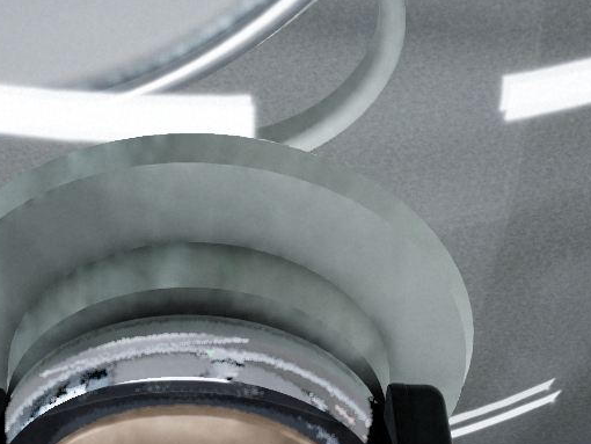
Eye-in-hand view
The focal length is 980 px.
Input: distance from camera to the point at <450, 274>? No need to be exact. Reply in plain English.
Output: From where the picture was taken, the point at <450, 274> is about 12 centimeters away.
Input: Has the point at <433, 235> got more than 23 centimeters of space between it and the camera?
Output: No
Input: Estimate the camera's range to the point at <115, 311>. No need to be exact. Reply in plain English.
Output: In this image, the depth of the point at <115, 311> is roughly 11 centimeters.
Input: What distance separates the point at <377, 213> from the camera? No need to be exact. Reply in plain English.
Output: In camera coordinates, the point at <377, 213> has a depth of 11 centimeters.
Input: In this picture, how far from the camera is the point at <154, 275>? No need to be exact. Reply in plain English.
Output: Seen from the camera, the point at <154, 275> lies at a depth of 11 centimeters.
